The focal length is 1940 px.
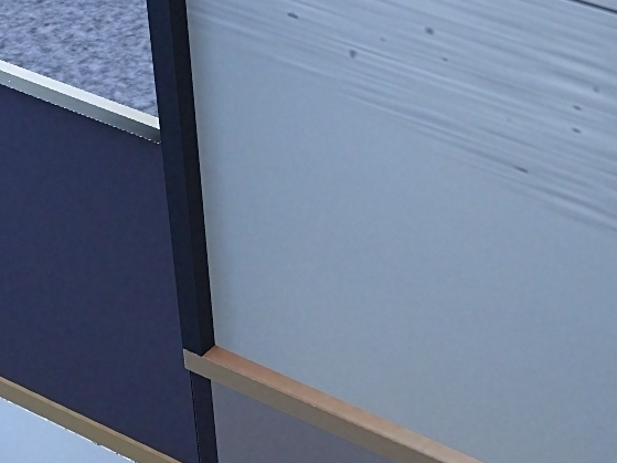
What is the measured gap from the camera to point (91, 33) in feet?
7.171

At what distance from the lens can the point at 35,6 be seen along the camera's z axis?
224.2 centimetres

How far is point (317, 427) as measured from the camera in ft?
2.851

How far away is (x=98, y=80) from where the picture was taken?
6.905 ft

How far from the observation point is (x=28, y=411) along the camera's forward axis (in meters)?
1.005

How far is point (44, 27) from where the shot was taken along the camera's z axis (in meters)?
2.202

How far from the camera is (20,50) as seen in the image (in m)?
2.163

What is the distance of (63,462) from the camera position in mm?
1011

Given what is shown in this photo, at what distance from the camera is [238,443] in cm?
91.1
